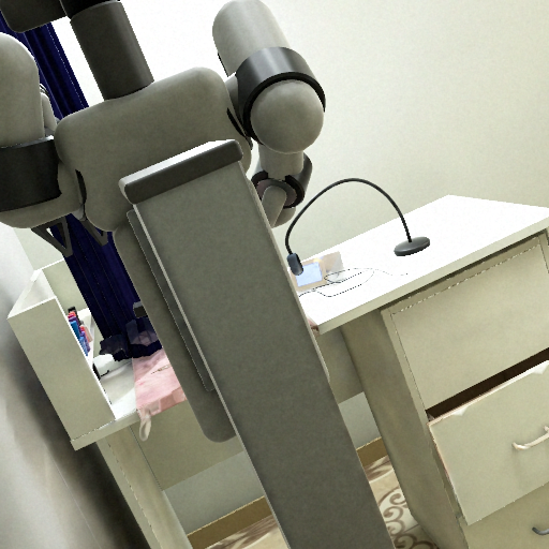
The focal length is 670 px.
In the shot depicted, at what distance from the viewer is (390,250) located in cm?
157.2

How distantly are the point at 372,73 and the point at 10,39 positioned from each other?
150.7 cm

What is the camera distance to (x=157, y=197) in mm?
587

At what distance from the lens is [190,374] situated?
0.77 m

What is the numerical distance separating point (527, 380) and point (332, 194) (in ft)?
2.86

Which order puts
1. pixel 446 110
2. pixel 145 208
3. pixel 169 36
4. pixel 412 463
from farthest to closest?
1. pixel 446 110
2. pixel 169 36
3. pixel 412 463
4. pixel 145 208

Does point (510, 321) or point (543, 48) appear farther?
point (543, 48)

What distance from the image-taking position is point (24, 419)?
1.15 metres

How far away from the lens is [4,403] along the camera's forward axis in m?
1.09

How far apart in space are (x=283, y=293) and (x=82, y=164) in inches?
10.18

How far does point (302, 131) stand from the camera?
0.71 m

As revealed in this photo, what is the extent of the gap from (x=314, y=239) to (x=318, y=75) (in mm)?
486

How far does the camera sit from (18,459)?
103.5 centimetres

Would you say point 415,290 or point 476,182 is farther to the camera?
point 476,182

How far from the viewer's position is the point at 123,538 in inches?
58.76

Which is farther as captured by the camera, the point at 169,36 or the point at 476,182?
the point at 476,182

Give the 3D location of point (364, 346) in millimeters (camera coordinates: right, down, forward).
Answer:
(214, 173, 1601)

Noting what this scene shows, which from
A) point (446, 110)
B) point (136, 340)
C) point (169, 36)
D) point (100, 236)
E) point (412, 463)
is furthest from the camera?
point (446, 110)

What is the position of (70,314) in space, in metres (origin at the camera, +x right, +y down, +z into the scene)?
(-0.396, 0.078, 1.299)

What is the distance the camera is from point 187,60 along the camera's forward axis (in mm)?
1874

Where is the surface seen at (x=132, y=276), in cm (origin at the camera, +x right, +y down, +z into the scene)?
(-15.6, 0.2, 73.7)

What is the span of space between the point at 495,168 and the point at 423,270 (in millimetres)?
965

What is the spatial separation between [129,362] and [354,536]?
36.39 inches
